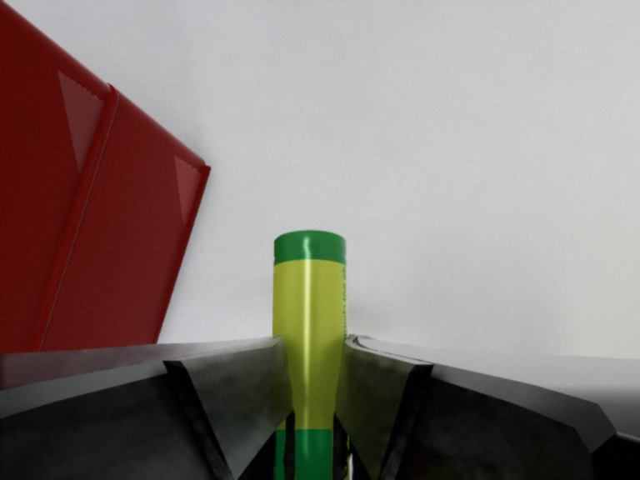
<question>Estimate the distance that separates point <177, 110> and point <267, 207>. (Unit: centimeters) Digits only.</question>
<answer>6.7</answer>
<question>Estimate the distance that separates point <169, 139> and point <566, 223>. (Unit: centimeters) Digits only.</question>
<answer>15.4</answer>
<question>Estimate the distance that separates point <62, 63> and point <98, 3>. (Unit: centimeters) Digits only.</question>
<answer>14.9</answer>
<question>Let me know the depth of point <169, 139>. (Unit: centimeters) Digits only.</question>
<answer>26.6</answer>
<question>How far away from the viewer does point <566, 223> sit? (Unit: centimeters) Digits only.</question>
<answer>24.8</answer>
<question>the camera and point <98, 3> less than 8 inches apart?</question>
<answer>no</answer>
